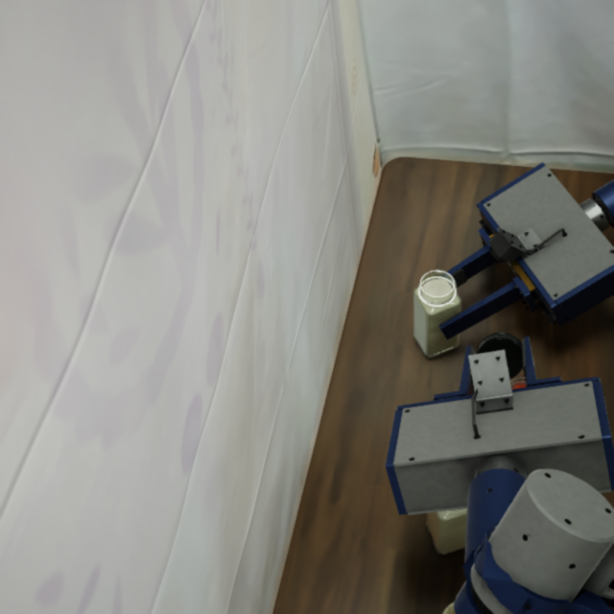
Let me know the depth of the spot at (493, 173). A rough figure will do. Write numbers in words.
Answer: One hundred eighteen centimetres.
Is it the spot at (439, 162) or the spot at (533, 524) that's closer to the camera?
Answer: The spot at (533, 524).
Given the spot at (449, 400) and the spot at (604, 253), return the one farther from the camera.
Answer: The spot at (604, 253).
What's the range from the camera to the spot at (379, 390)? A rough figure will do. Write numbers in words.
Answer: One hundred one centimetres.
Depth of the spot at (425, 507) from the viewer? A rough figure will do. Write numbers in words.
Answer: Sixty-eight centimetres.
